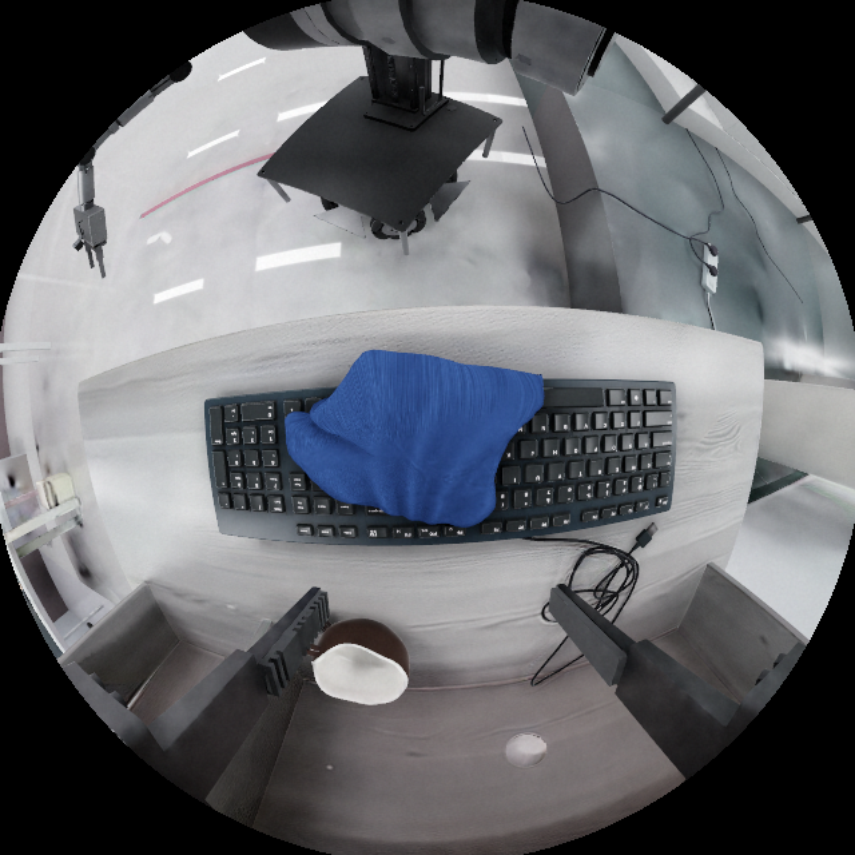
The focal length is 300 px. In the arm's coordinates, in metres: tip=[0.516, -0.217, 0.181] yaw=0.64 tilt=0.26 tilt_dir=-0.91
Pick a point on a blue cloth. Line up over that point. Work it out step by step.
Blue cloth: pixel (389, 445)
Where the gripper would land: (434, 505)
Offset right in the image: about -0.031 m
Offset up in the image: about 0.042 m
Image right, in the arm's axes = (cos(yaw), sin(yaw)) = (cos(0.64), sin(0.64)) = (0.802, 0.597)
Image up, in the arm's axes = (-sin(yaw), cos(yaw)) = (-0.597, 0.802)
Move = offset right * image right + offset up * image up = -0.031 * (0.802, 0.597) + 0.042 * (-0.597, 0.802) = (-0.050, 0.015) m
New position = tip + move = (0.516, -0.217) + (-0.050, 0.015) = (0.466, -0.202) m
Length of the move = sqrt((-0.050)^2 + 0.015^2) = 0.052 m
Lined up before the move (within 0.02 m)? 0.052 >= 0.02, so no
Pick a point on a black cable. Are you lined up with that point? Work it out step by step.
Black cable: pixel (645, 533)
Where the gripper would land: (434, 505)
Offset right in the image: about 0.236 m
Offset up in the image: about -0.068 m
Image right, in the arm's axes = (cos(yaw), sin(yaw)) = (cos(0.64), sin(0.64)) = (0.802, 0.597)
Image up, in the arm's axes = (-sin(yaw), cos(yaw)) = (-0.597, 0.802)
Move = offset right * image right + offset up * image up = 0.236 * (0.802, 0.597) + (-0.068) * (-0.597, 0.802) = (0.230, 0.086) m
New position = tip + move = (0.516, -0.217) + (0.230, 0.086) = (0.746, -0.131) m
Length of the move = sqrt(0.230^2 + 0.086^2) = 0.246 m
Lined up (within 0.02 m)? 0.246 >= 0.02, so no
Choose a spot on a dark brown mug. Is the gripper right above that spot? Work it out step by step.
Dark brown mug: pixel (373, 676)
Where the gripper would land: (434, 505)
Offset right in the image: about -0.068 m
Offset up in the image: about -0.246 m
Image right, in the arm's axes = (cos(yaw), sin(yaw)) = (cos(0.64), sin(0.64)) = (0.802, 0.597)
Image up, in the arm's axes = (-sin(yaw), cos(yaw)) = (-0.597, 0.802)
Move = offset right * image right + offset up * image up = -0.068 * (0.802, 0.597) + (-0.246) * (-0.597, 0.802) = (0.092, -0.238) m
New position = tip + move = (0.516, -0.217) + (0.092, -0.238) = (0.608, -0.455) m
Length of the move = sqrt(0.092^2 + (-0.238)^2) = 0.255 m
Lined up (within 0.02 m)? 0.255 >= 0.02, so no
